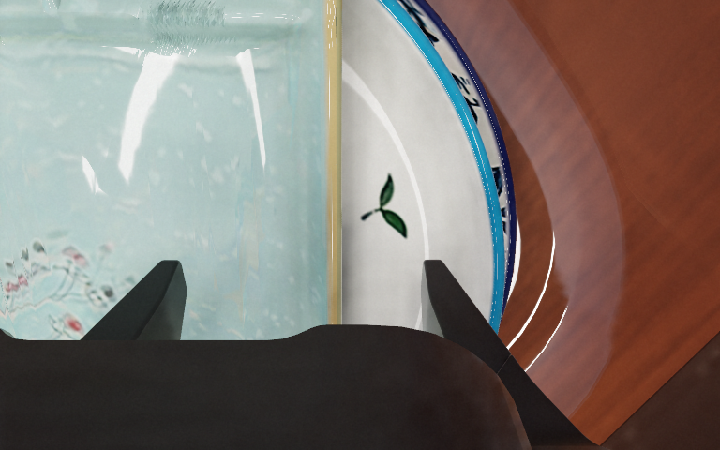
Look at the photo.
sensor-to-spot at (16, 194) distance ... 19.2 centimetres
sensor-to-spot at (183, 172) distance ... 18.2 centimetres
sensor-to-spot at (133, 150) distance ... 18.1 centimetres
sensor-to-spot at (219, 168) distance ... 18.0 centimetres
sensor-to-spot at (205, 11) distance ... 15.5 centimetres
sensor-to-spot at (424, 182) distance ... 18.7 centimetres
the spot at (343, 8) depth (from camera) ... 17.2 centimetres
